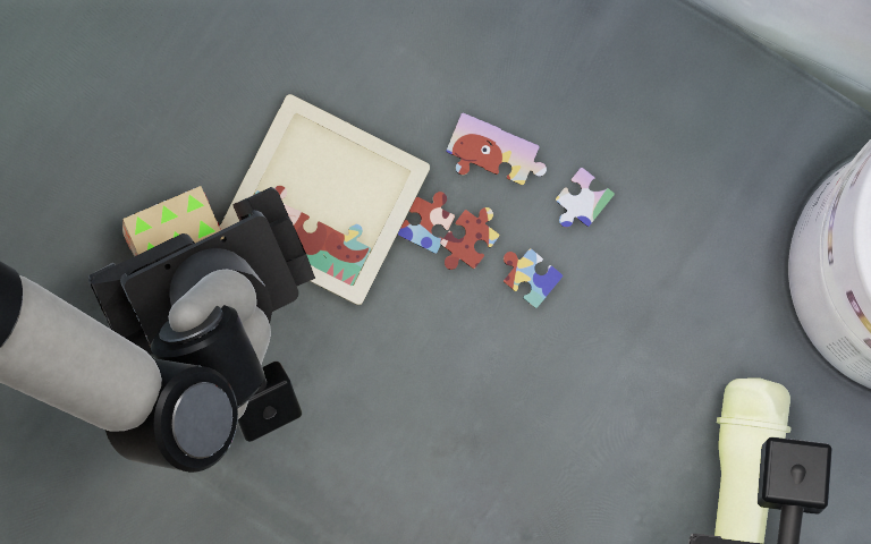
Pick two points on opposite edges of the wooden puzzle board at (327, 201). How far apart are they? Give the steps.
Real size ≈ 11.0 cm
Edges: (251, 163), (395, 236)
Size in pixels = √((395 - 251)² + (236 - 163)²) = 161 px
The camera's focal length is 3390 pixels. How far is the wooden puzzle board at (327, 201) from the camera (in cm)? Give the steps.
Distance = focal length × real size / size in pixels = 3390 × 11.0 / 161 = 231.6 cm
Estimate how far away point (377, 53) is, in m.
2.340
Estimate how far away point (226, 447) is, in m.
2.044
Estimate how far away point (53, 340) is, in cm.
195.0
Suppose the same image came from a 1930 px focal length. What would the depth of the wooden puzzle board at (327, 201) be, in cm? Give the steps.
Distance = focal length × real size / size in pixels = 1930 × 11.0 / 161 = 131.9 cm
